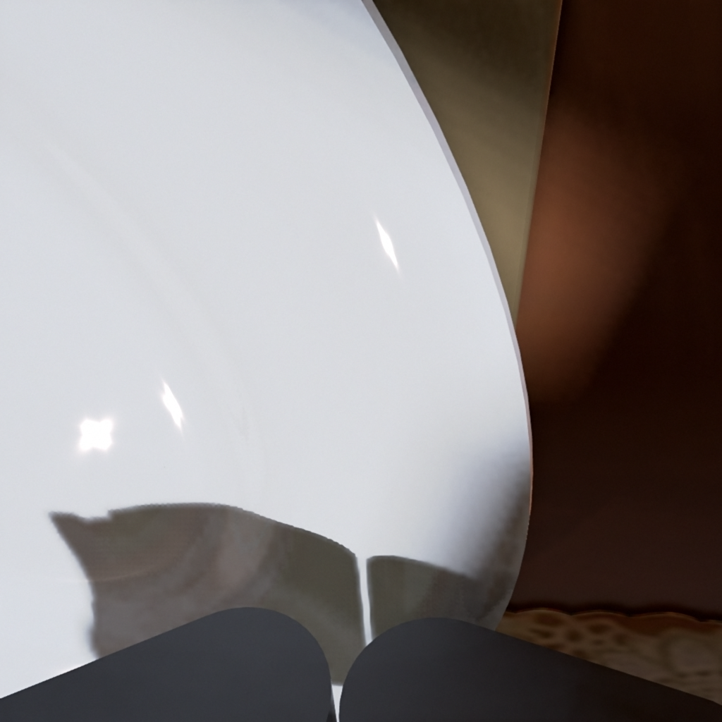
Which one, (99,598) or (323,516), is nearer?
(323,516)

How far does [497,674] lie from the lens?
8.5 centimetres

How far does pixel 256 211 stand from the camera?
2.90 inches

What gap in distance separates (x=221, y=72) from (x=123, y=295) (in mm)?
50

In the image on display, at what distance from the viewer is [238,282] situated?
0.274 feet

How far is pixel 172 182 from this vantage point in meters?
0.08

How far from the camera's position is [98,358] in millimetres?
115

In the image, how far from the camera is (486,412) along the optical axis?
0.08 metres

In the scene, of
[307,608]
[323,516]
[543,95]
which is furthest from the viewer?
[307,608]

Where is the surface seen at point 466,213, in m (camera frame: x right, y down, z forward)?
(0.010, -0.014, 0.063)

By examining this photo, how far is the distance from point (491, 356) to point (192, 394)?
0.06 meters

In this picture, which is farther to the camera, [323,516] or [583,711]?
[323,516]

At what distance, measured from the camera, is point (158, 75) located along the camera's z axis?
2.59 inches

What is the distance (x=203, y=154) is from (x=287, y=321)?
0.075 ft

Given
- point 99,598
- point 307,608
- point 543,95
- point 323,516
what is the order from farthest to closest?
point 99,598, point 307,608, point 323,516, point 543,95

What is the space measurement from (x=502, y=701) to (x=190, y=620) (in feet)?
0.31

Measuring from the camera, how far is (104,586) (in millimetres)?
168

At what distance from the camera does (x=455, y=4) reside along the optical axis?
0.07 m

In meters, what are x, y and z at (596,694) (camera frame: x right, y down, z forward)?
(0.029, 0.041, 0.082)

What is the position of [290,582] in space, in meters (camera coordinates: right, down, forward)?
(-0.014, 0.043, 0.129)

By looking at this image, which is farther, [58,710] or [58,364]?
[58,364]

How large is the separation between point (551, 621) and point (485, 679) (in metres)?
0.07
